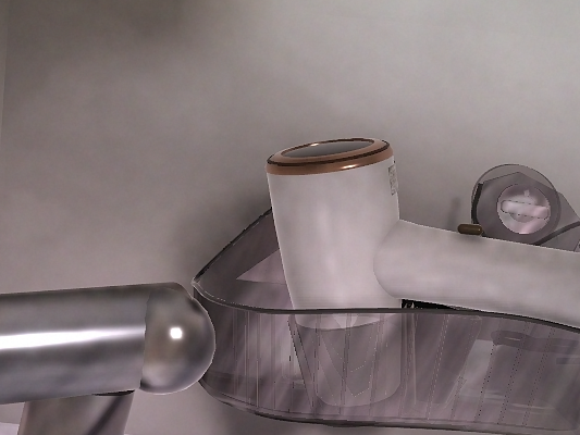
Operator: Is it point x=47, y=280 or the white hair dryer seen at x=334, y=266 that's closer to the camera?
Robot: the white hair dryer seen at x=334, y=266
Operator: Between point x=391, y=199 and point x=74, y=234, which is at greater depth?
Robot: point x=74, y=234
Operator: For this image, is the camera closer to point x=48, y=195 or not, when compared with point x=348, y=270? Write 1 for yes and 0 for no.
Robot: 0
